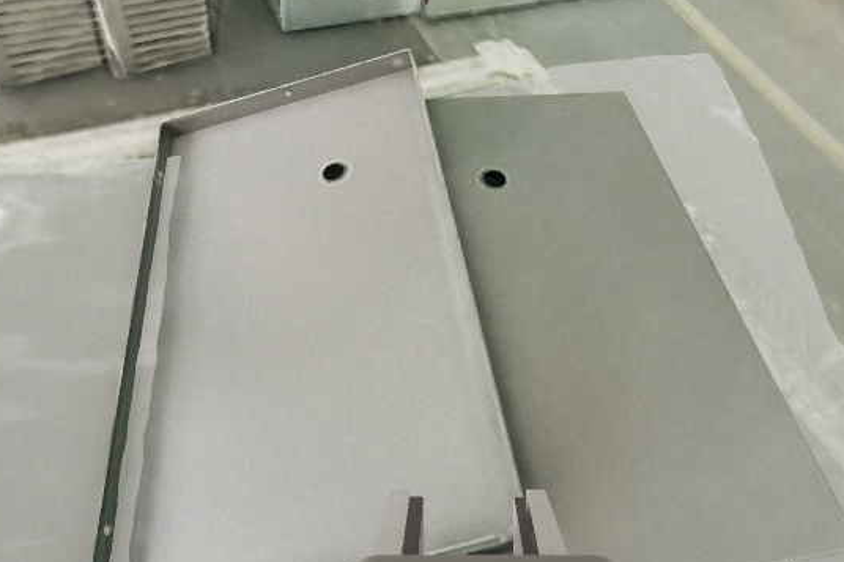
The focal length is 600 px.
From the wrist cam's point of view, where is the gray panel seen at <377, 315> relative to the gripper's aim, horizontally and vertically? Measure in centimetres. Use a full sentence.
Relative to where the gripper currently aims, the gray panel seen at <377, 315> lies 3.5 cm left and 1.2 cm up.

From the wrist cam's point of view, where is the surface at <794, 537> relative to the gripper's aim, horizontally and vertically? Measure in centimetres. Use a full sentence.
Relative to where the gripper currently aims, the surface at <794, 537> lies 11.3 cm right and 5.2 cm down.

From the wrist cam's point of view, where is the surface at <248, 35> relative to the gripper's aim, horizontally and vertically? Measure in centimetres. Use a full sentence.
Relative to where the gripper currently aims, the surface at <248, 35> lies 14.7 cm left and 15.9 cm up.

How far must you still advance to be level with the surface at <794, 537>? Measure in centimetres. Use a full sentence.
The forward offset of the surface at <794, 537> from the gripper's fingertips along the approach axis is 7.0 cm.

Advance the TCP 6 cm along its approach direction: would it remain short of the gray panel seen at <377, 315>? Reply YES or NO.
YES.

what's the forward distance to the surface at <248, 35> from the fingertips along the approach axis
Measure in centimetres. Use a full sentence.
The remaining forward travel before the fingers are even with the surface at <248, 35> is 30.0 cm.

